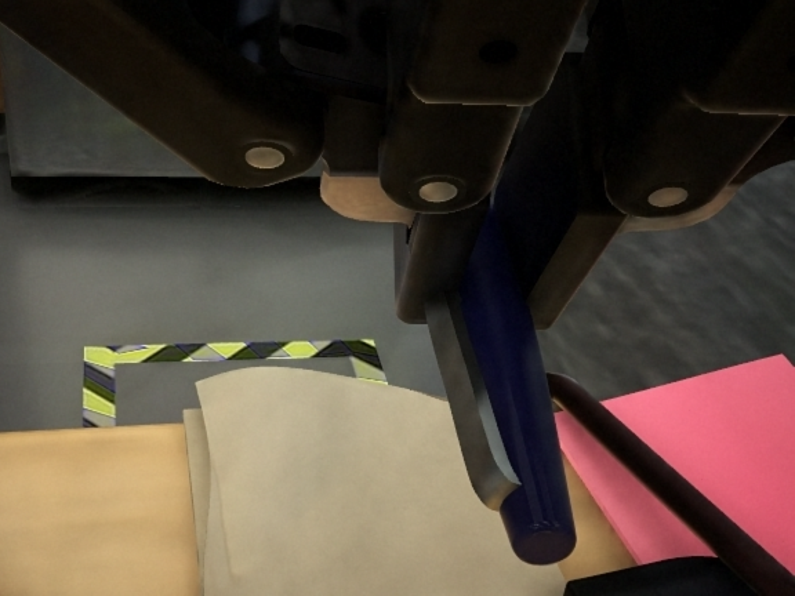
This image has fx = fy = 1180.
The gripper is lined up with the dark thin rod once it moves 2.9 inches right and 1.0 inches down.
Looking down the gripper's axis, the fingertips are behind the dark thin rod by 3.4 inches.
